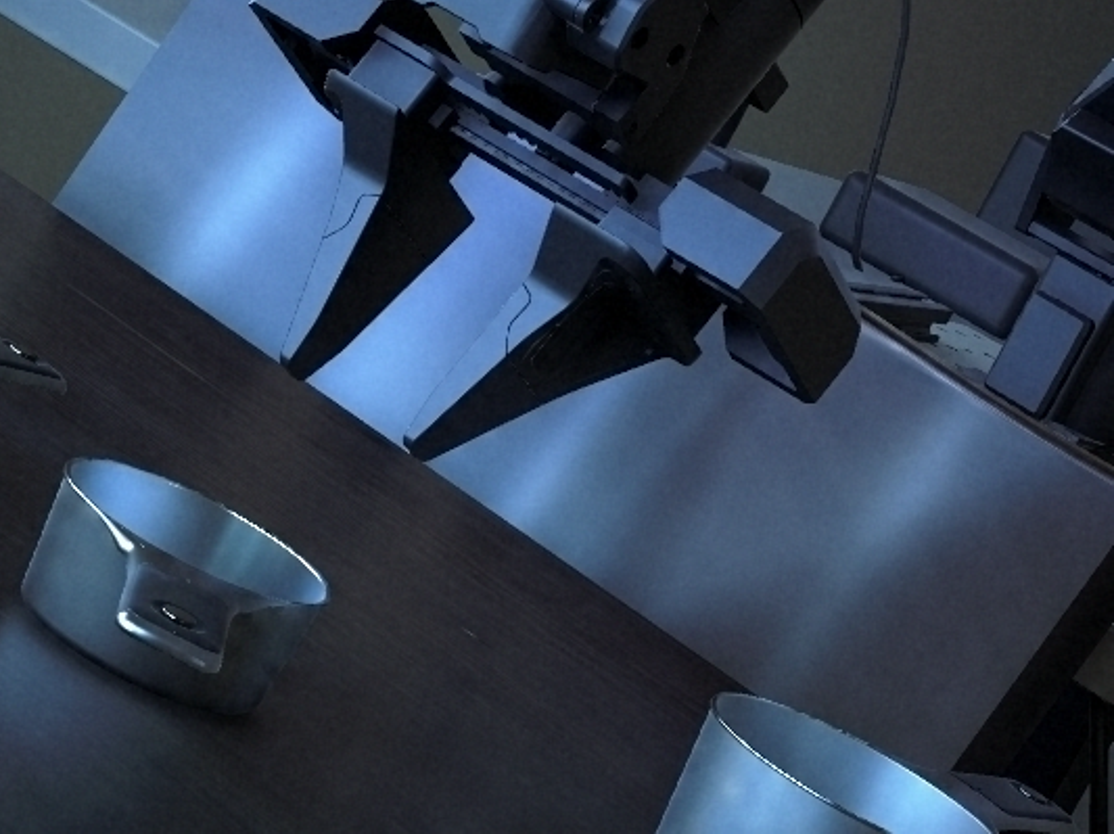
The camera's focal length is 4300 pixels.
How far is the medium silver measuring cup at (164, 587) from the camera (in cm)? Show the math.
True size: about 6.8 cm
Endpoints: (44, 527), (292, 651)
Size in the image = sqrt((292 - 44)^2 + (651 - 527)^2) = 277 px
Depth = focal length * true size / size in the image = 4300 * 6.8 / 277 = 105.6 cm
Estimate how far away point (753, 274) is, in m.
1.062
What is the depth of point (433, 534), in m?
1.361
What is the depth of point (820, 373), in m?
1.098
